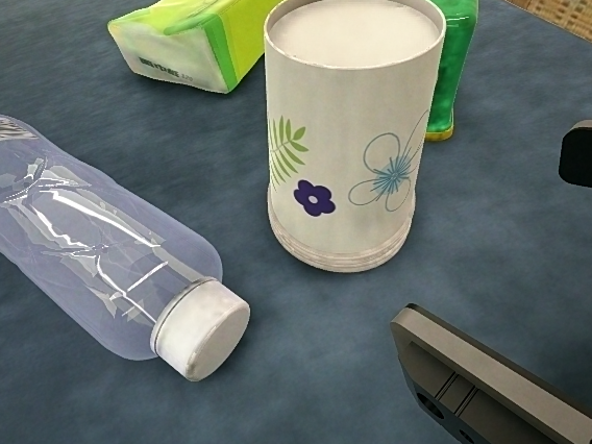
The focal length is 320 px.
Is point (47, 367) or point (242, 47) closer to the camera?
point (47, 367)

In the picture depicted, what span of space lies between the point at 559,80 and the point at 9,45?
0.485 m

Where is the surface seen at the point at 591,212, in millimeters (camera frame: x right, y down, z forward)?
(156, -5, 168)

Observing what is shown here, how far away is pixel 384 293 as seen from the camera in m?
0.152

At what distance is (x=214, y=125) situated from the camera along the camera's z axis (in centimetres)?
22.6

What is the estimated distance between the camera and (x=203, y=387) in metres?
0.136

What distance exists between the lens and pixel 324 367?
5.39 inches

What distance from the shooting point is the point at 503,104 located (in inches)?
8.60

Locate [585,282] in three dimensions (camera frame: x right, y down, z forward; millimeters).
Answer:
(134, 28, 149)

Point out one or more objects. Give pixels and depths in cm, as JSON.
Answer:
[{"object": "translucent plastic bottle", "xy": [43, 195], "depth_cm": 12.8}]

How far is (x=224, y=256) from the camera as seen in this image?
0.553 feet

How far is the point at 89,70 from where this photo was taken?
278mm

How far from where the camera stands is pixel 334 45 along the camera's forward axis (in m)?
0.094

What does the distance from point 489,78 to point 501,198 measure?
0.115 m

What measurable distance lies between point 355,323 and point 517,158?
0.143 meters

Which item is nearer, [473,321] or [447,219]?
[473,321]

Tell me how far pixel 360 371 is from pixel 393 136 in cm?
9.6

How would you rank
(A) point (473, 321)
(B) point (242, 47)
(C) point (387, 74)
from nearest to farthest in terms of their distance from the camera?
(C) point (387, 74) → (A) point (473, 321) → (B) point (242, 47)
